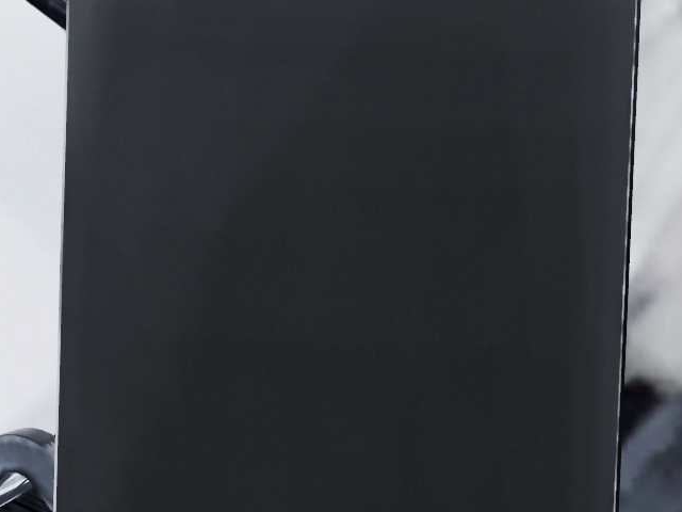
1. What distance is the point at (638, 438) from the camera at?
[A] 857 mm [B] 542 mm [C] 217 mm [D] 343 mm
[C]
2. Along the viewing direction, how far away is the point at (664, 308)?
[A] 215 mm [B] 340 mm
[A]
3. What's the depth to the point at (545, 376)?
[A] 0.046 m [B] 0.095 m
[A]
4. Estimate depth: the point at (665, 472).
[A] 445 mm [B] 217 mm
[B]
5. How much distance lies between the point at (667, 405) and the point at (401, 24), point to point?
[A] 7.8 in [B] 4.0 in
[A]
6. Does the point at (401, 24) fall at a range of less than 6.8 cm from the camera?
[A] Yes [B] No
[A]
